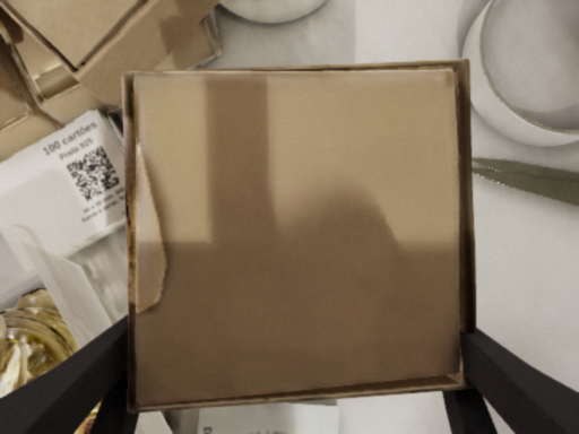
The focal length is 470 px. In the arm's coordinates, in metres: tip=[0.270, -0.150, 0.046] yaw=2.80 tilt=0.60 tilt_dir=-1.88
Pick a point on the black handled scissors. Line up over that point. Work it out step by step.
Black handled scissors: at (524, 173)
Spot straight below the gripper: (293, 323)
Gap right in the picture ≈ 0.110 m
Gap up in the picture ≈ 0.056 m
Picture right, in the arm's axes = (cos(yaw), sin(yaw)) = (cos(2.80), sin(2.80)) = (-0.942, 0.335)
Picture up, in the arm's axes = (-sin(yaw), cos(yaw)) = (-0.335, -0.942)
Move = gap right × picture right + gap up × picture up = 0.110 × (-0.942, 0.335) + 0.056 × (-0.335, -0.942) = (-0.122, -0.016) m
Goal = tip + move = (0.270, -0.150) + (-0.122, -0.016) = (0.148, -0.166) m
Distance to move = √((-0.122)² + (-0.016)²) = 0.123 m
Already lined up (within 0.02 m)? 0.123 ≥ 0.02, so no
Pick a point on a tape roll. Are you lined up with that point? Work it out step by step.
Tape roll: at (486, 88)
Spot straight below the gripper: (293, 323)
Gap right in the picture ≈ 0.085 m
Gap up in the picture ≈ 0.092 m
Picture right, in the arm's axes = (cos(yaw), sin(yaw)) = (cos(2.80), sin(2.80)) = (-0.942, 0.335)
Picture up, in the arm's axes = (-sin(yaw), cos(yaw)) = (-0.335, -0.942)
Move = gap right × picture right + gap up × picture up = 0.085 × (-0.942, 0.335) + 0.092 × (-0.335, -0.942) = (-0.111, -0.058) m
Goal = tip + move = (0.270, -0.150) + (-0.111, -0.058) = (0.159, -0.208) m
Distance to move = √((-0.111)² + (-0.058)²) = 0.125 m
Lined up (within 0.02 m)? 0.125 ≥ 0.02, so no
